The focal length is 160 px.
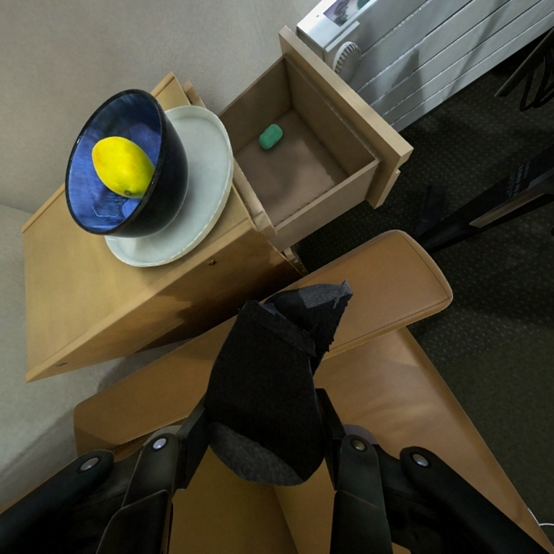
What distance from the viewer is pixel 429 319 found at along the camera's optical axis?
2.320 ft

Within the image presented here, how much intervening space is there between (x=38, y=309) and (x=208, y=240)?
43.8 cm

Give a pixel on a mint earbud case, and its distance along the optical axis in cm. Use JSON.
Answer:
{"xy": [274, 134], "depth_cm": 40.4}

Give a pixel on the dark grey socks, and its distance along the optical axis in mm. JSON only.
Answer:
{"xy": [294, 332], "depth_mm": 79}

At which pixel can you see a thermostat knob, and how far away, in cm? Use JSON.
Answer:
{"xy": [352, 50], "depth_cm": 35.3}

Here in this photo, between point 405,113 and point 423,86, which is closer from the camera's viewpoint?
point 423,86

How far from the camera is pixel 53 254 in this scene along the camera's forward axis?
0.353m

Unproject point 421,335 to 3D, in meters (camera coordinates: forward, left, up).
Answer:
(0.708, -0.639, -0.257)

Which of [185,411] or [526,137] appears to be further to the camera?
[526,137]

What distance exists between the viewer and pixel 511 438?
604 mm

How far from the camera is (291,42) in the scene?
0.310 m

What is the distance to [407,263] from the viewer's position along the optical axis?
177 mm

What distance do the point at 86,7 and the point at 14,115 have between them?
0.850ft

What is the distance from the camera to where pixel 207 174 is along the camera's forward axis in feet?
0.779

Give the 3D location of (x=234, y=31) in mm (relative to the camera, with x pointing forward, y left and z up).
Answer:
(363, 97, 556)

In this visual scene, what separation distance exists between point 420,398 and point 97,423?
641 mm

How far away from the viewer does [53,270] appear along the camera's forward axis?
0.344 metres

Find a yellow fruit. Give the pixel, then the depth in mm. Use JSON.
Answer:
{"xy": [133, 171], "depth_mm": 204}

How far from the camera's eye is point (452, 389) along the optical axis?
67.1cm

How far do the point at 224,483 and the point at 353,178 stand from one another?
655 millimetres

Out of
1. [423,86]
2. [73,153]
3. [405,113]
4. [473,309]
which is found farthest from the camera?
[473,309]
